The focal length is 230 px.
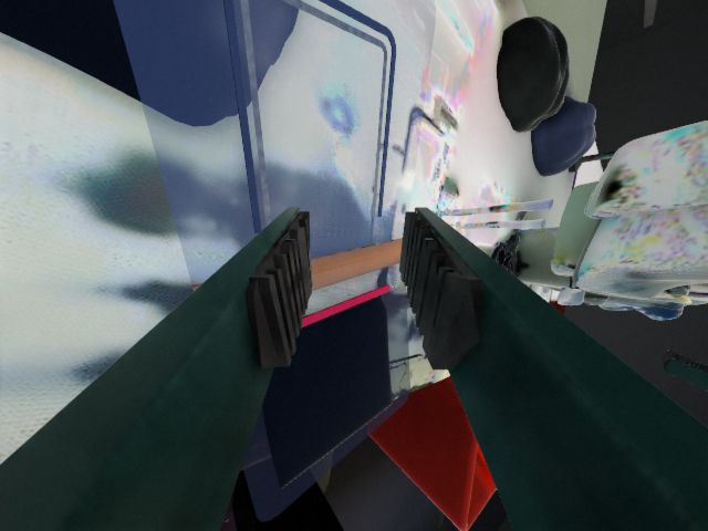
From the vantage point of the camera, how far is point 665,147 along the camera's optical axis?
0.13 metres

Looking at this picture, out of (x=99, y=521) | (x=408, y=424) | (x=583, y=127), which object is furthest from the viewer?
(x=408, y=424)

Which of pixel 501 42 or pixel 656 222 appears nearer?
pixel 656 222

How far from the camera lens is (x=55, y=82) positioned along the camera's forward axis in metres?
0.09

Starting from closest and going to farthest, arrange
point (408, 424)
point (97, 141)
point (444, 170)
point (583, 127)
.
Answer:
1. point (97, 141)
2. point (444, 170)
3. point (583, 127)
4. point (408, 424)

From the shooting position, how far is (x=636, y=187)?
5.38 inches

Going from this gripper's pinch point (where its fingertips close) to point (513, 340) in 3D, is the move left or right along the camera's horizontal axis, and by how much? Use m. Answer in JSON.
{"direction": "right", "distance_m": 0.019}

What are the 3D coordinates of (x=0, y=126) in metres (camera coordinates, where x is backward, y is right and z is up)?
(-0.088, -0.136, 0.054)

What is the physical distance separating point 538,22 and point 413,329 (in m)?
0.42

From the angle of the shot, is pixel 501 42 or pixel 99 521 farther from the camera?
pixel 501 42

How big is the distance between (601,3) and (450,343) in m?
1.17

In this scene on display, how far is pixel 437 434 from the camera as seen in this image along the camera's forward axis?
2.140ft

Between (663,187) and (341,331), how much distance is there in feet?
0.74

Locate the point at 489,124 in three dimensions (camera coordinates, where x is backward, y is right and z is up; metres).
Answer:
(-0.326, 0.194, 0.202)

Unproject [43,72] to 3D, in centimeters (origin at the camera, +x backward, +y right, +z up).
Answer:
(-9.2, -12.6, 7.8)

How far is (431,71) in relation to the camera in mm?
236

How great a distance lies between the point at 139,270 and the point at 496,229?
1.470ft

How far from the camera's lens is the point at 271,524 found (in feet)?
1.40

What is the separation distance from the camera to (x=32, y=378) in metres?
0.10

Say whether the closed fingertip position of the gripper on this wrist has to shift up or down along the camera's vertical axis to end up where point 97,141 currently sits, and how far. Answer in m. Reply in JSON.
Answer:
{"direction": "up", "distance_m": 0.048}

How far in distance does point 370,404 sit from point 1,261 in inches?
10.20

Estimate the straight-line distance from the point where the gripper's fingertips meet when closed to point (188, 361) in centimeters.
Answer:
6.2

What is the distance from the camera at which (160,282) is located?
0.12 metres

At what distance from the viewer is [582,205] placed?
182 mm

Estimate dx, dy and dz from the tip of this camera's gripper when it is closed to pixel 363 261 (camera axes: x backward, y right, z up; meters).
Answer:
(-0.126, 0.007, -0.005)

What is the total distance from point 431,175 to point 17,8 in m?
0.27

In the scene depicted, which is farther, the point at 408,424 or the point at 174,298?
the point at 408,424
